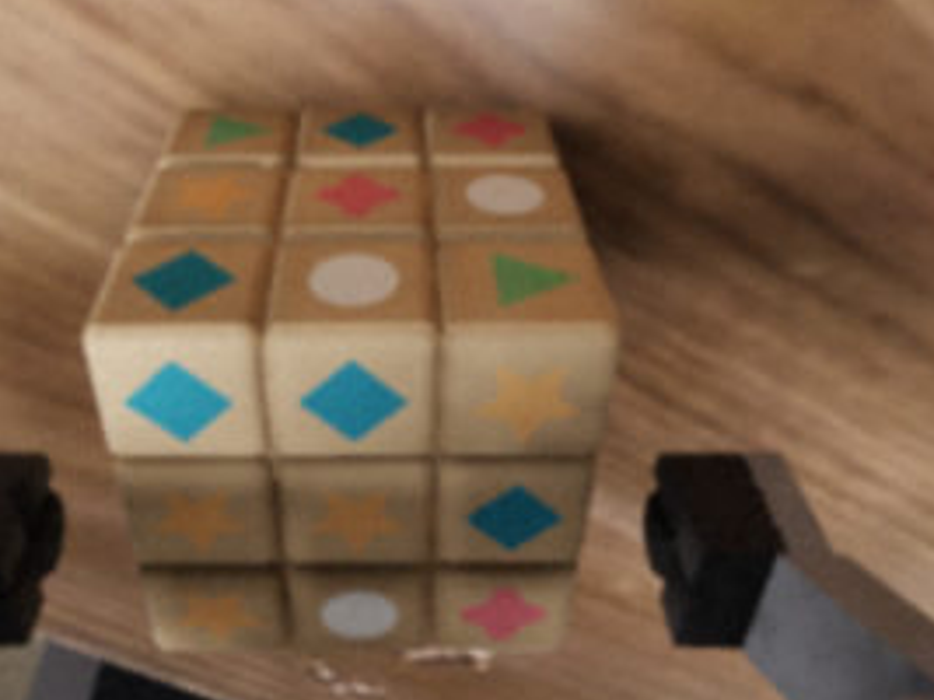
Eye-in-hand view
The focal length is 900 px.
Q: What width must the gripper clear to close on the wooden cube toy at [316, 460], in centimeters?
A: 5.5 centimeters
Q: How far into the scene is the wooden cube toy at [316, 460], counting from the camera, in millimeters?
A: 103 millimeters
